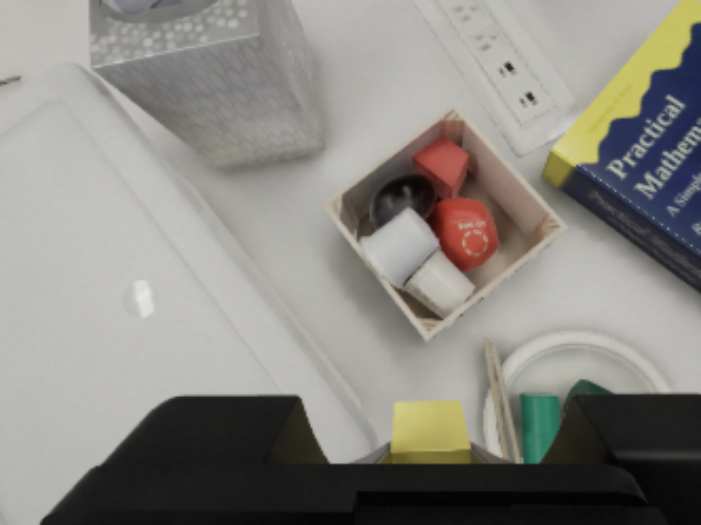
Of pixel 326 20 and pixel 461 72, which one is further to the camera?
pixel 326 20

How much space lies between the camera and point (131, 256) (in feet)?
0.787

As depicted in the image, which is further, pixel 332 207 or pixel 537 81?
pixel 537 81

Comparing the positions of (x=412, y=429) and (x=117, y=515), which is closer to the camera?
(x=117, y=515)

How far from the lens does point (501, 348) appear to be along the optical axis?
279mm

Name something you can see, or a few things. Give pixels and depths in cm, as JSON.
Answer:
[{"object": "tissue box", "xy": [233, 41], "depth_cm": 24.2}, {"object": "red rounded toy", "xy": [467, 249], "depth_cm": 26.2}, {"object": "blue book", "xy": [664, 133], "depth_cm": 24.4}]

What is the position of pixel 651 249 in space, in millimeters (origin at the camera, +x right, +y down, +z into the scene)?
(256, -11, 256)

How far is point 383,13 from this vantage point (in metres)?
0.382

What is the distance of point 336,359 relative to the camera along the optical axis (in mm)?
314

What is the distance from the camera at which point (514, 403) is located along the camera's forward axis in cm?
26.4

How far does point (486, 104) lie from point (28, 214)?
0.354 meters

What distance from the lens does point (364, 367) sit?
306mm

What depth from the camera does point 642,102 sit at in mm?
253

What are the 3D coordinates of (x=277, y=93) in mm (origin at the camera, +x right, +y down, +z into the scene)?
(-47, -122, 286)

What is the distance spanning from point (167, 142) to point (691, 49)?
0.481 m

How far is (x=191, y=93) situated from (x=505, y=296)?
0.933 feet

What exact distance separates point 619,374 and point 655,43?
27.5cm

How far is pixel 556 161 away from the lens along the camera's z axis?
0.886ft
